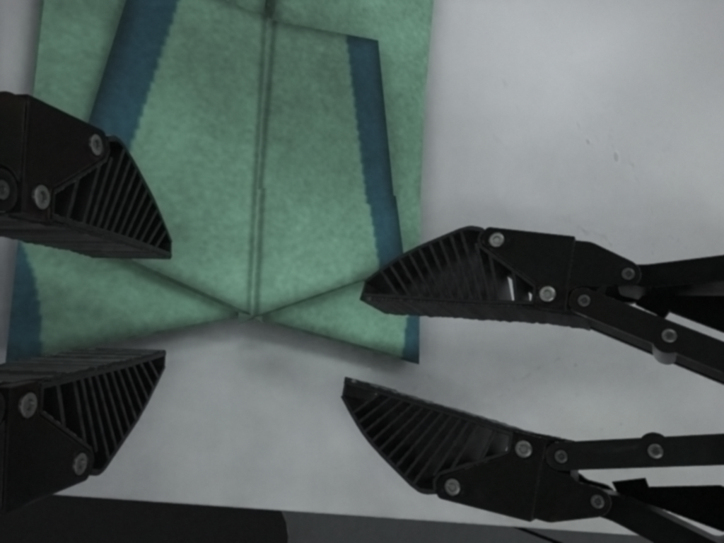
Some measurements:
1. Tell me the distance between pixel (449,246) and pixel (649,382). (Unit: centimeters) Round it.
21
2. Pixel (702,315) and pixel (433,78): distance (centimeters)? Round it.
17
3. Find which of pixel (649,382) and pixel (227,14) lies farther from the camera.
pixel (649,382)
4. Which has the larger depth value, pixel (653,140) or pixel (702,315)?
pixel (653,140)
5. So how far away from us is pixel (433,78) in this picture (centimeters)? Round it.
30
